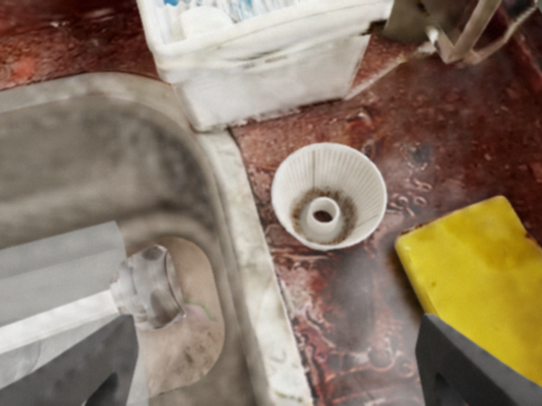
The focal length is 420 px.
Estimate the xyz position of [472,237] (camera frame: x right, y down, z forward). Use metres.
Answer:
(0.115, 0.019, 0.239)

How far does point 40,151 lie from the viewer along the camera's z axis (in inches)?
13.36

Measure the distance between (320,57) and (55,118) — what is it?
0.645 feet

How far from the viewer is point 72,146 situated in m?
0.34

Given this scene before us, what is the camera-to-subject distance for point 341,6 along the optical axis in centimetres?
20.5

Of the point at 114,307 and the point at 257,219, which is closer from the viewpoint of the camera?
the point at 257,219

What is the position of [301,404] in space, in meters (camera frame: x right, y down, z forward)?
(0.016, 0.108, 0.227)

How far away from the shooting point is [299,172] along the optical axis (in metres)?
0.25

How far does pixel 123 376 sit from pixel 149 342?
1.228ft

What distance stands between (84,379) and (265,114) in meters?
0.23

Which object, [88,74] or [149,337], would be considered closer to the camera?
[88,74]

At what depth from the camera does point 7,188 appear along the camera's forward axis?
37.2 centimetres

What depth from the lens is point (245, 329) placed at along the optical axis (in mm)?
244

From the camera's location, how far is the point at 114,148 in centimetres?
35.8

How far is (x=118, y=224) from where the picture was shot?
49.1 cm

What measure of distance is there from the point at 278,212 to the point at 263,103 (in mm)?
88

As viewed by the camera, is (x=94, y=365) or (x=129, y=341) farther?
(x=129, y=341)
